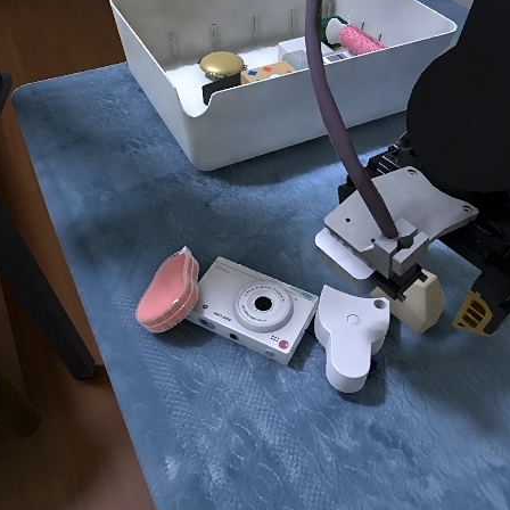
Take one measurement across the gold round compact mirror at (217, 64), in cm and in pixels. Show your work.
Actual size ≈ 5.5 cm
Edge pixels: (201, 68), (243, 59)
Size in pixels = √((243 − 201)² + (68 − 59)²) = 43 px
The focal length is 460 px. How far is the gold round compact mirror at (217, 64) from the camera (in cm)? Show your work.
Depth = focal length × actual size / size in pixels = 460 × 5.5 / 43 = 58.8 cm
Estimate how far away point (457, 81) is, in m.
0.163
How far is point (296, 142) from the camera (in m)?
0.498
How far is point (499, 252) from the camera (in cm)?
25.1
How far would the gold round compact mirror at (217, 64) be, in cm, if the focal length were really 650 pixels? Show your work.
Depth = focal length × actual size / size in pixels = 650 × 5.5 / 43 = 83.1 cm
